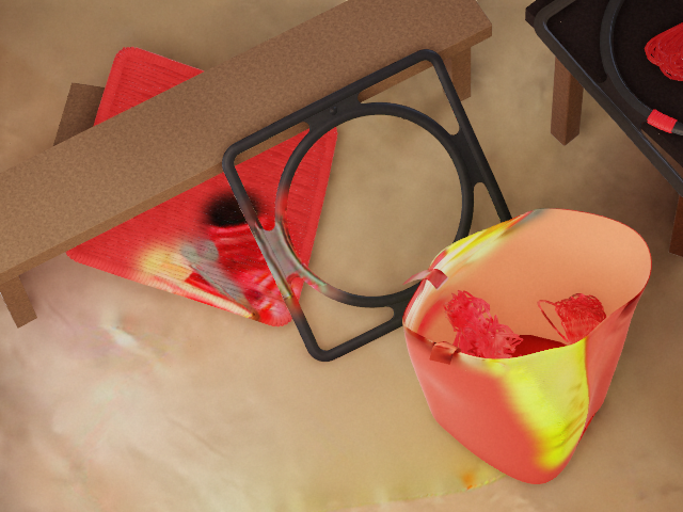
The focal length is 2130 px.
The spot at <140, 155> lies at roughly 2.7 meters from the camera.
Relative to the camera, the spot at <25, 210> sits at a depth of 2.7 meters.
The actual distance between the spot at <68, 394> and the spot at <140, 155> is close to 0.3 meters.
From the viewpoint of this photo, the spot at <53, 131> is 3.0 meters away.
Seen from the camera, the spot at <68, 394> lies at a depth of 2.8 meters.
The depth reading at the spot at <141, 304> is 2.8 meters.
